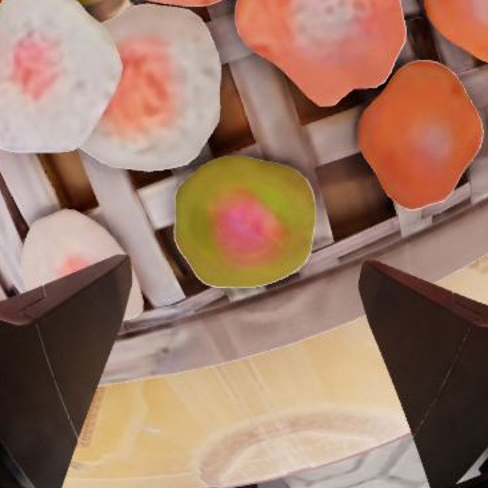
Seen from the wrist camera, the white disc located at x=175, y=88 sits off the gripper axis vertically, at 2.3 inches up.
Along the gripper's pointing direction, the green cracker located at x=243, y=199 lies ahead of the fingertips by 1.5 inches.
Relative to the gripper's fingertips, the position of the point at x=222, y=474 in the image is lower.
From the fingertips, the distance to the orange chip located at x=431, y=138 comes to 3.9 inches.
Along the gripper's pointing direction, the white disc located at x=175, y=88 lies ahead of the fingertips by 1.5 inches.
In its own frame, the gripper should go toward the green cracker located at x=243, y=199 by 0.0 inches left and 0.5 inches up.
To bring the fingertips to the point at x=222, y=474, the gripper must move 0.5 inches left, 9.0 inches down and 2.2 inches forward.
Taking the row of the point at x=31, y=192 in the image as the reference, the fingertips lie below it.
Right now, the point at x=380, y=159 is 3.0 inches from the gripper tips.
